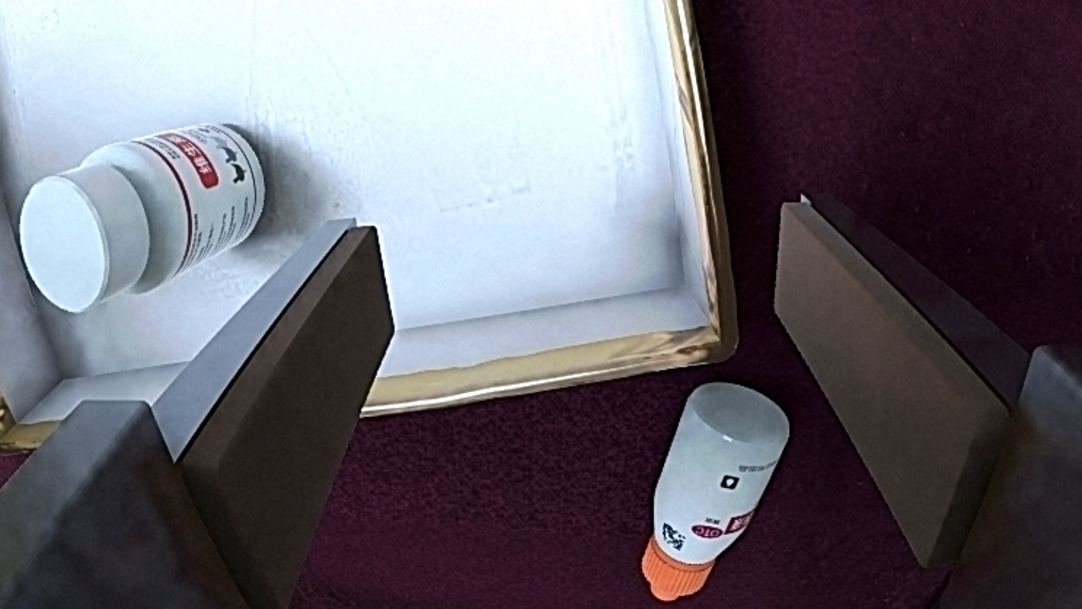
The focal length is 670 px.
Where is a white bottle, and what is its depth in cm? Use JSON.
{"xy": [744, 421], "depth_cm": 16.1}
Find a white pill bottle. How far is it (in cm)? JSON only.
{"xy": [213, 193], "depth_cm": 14.0}
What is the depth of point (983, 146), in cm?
15.7
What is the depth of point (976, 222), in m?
0.164
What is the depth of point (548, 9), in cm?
14.9
